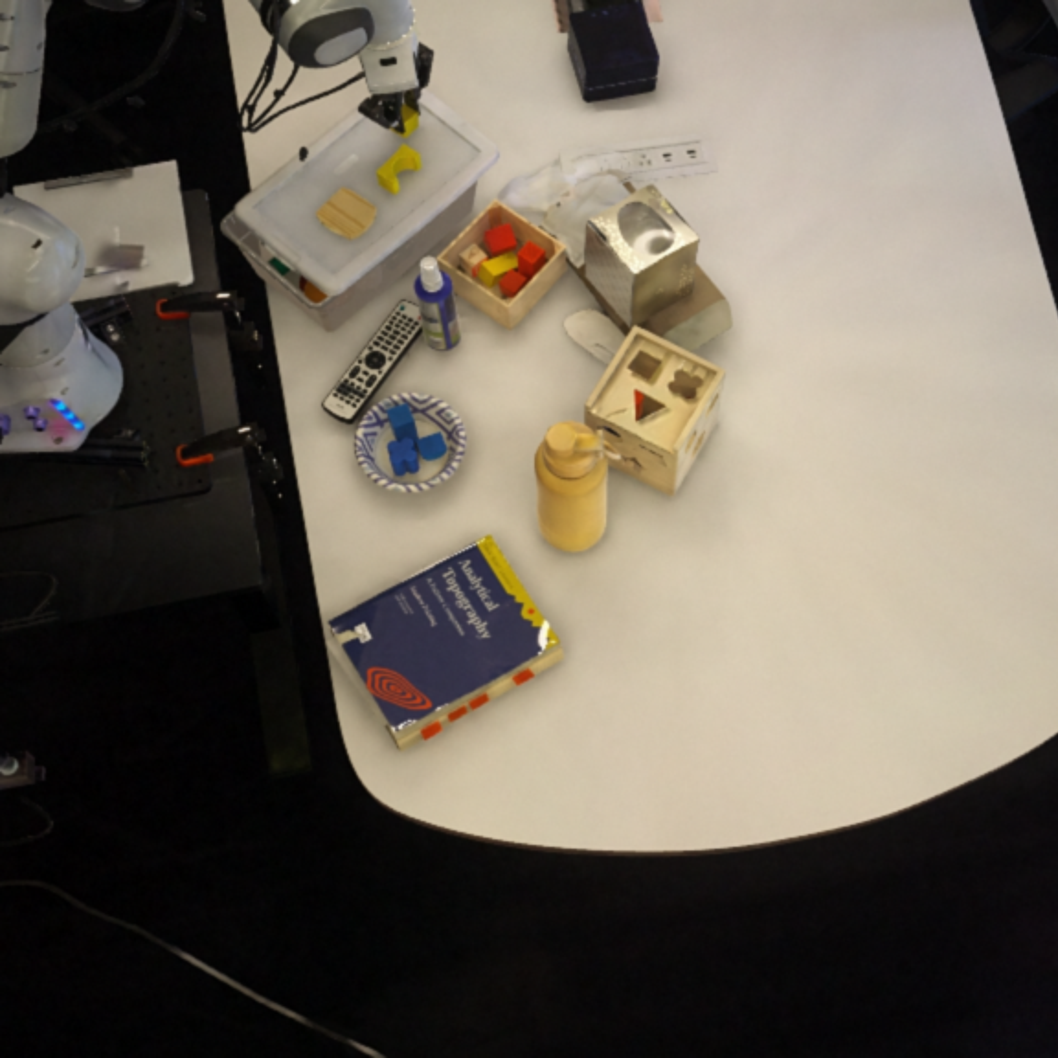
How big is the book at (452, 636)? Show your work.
Real span ≈ 23.8 cm
Edge pixels: (366, 686), (528, 593)
Span in pixels = √((528 - 366)² + (686 - 593)²) = 187 px
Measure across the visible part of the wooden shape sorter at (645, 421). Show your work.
Real span ≈ 19.4 cm
Edge pixels: (621, 471), (682, 349)
Span in pixels = √((682 - 621)² + (471 - 349)²) = 136 px
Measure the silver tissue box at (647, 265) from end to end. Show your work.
Real span ≈ 16.7 cm
Edge pixels: (611, 205), (671, 304)
Span in pixels = √((671 - 611)² + (304 - 205)²) = 116 px
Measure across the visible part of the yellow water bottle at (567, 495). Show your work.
Real span ≈ 8.8 cm
Edge pixels: (536, 495), (605, 495)
Span in pixels = 605 - 536 = 69 px
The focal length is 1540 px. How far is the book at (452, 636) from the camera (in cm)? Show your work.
Distance = focal length · real span / span in pixels = 1540 · 23.8 / 187 = 196.0 cm
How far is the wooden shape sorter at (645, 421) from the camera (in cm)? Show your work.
Distance = focal length · real span / span in pixels = 1540 · 19.4 / 136 = 219.7 cm
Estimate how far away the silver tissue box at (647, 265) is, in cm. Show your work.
Distance = focal length · real span / span in pixels = 1540 · 16.7 / 116 = 221.7 cm
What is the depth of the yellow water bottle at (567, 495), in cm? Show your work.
Distance = focal length · real span / span in pixels = 1540 · 8.8 / 69 = 196.4 cm
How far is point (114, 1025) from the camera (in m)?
2.505
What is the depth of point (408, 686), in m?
1.929
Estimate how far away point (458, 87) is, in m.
2.374
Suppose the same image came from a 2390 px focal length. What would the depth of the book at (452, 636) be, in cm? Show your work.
Distance = focal length · real span / span in pixels = 2390 · 23.8 / 187 = 304.2 cm
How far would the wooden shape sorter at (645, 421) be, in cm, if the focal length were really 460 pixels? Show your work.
Distance = focal length · real span / span in pixels = 460 · 19.4 / 136 = 65.6 cm
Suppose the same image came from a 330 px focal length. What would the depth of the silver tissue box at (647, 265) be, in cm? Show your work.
Distance = focal length · real span / span in pixels = 330 · 16.7 / 116 = 47.5 cm
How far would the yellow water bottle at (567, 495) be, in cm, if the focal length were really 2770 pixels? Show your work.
Distance = focal length · real span / span in pixels = 2770 · 8.8 / 69 = 353.3 cm
